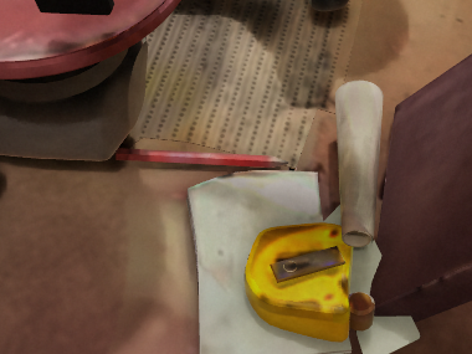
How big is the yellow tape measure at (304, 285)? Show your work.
Real size ~ 6.3 cm
Endpoints: (281, 226), (326, 340)
Apparent size = sqrt((326 - 281)**2 + (340 - 226)**2) = 123 px
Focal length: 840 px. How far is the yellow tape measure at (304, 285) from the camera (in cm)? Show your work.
Distance = focal length * real size / apparent size = 840 * 6.3 / 123 = 43.0 cm
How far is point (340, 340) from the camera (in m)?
0.412
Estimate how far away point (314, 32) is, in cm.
54.5
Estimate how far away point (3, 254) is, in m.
0.439
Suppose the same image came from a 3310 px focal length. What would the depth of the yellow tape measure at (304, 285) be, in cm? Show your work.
Distance = focal length * real size / apparent size = 3310 * 6.3 / 123 = 169.5 cm
